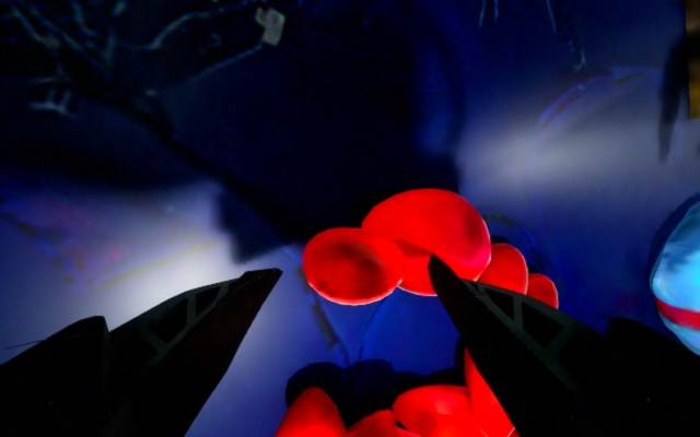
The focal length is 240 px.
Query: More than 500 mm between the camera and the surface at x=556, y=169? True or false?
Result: False.
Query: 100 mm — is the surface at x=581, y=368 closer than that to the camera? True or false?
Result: True.
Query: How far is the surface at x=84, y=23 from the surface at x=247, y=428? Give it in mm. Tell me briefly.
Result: I'd say 244 mm.
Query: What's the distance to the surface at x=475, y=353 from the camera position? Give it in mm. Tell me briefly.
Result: It's 84 mm away.
